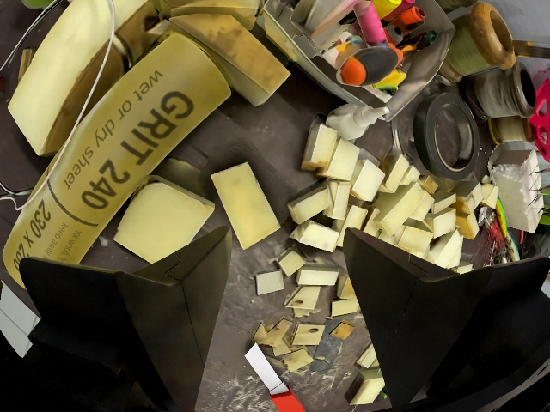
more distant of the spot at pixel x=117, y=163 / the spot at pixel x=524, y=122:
The spot at pixel x=524, y=122.
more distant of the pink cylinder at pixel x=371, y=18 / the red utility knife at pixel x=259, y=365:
The red utility knife.
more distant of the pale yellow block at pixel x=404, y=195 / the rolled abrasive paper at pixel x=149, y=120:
The pale yellow block.
